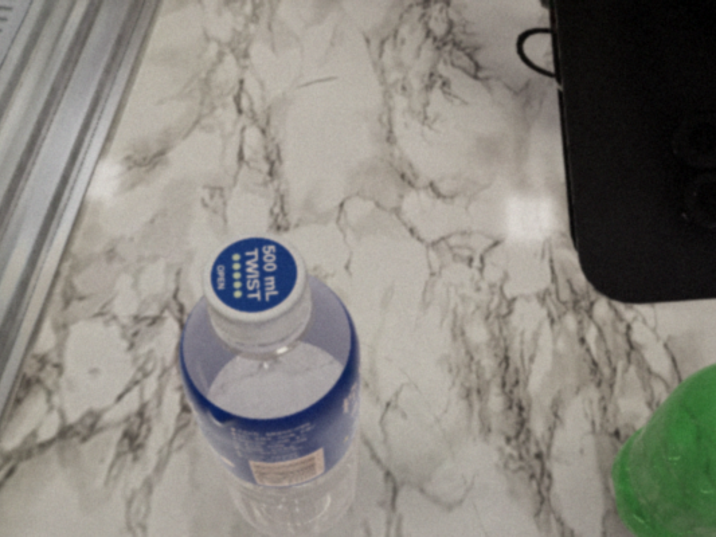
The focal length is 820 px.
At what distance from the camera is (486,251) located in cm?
48.2

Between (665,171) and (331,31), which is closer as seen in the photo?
(665,171)

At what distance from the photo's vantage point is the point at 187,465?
0.416 m

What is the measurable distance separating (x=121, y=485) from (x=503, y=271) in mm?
239

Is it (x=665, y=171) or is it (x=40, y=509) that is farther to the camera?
(x=40, y=509)

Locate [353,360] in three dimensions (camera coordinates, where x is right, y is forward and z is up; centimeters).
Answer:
(-0.1, 26.8, -3.0)

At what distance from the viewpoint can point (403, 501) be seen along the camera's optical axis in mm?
408

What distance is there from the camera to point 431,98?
54.1 cm

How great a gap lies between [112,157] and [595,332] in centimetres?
31.2

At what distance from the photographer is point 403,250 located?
1.581ft

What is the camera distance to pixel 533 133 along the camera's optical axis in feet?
1.730

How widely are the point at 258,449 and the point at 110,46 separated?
15.51 inches

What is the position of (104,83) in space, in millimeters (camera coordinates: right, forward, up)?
(-174, 561, 127)

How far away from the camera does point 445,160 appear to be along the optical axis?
516 millimetres

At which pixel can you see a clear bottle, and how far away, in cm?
(276,479), 29.9 cm

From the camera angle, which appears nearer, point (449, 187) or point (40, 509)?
point (40, 509)

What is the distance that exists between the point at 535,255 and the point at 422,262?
2.64 inches

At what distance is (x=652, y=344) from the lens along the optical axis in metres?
0.453
